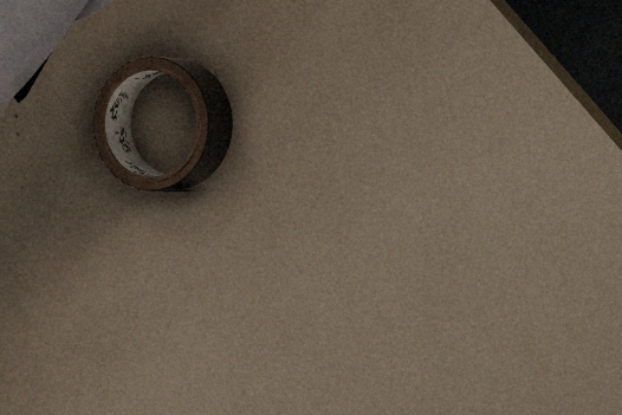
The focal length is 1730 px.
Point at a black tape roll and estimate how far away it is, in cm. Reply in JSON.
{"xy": [205, 155], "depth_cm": 59.7}
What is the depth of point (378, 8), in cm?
58.0
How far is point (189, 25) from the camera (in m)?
0.62
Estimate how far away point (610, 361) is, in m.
0.55
